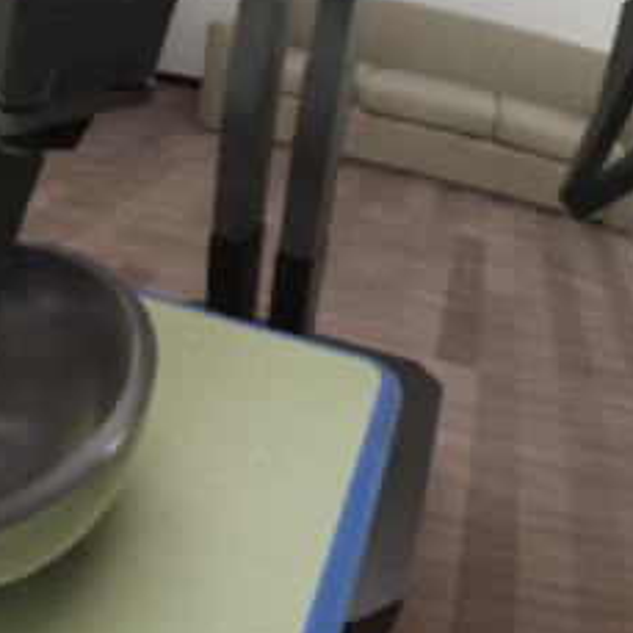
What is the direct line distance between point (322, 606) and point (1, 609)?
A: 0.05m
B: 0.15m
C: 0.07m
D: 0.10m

D

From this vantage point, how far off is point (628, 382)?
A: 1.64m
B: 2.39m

A

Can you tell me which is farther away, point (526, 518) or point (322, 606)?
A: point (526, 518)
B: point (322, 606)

A

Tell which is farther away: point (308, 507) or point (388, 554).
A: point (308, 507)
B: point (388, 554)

B

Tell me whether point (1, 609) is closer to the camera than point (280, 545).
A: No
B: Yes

B

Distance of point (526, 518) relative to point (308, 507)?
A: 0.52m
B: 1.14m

B

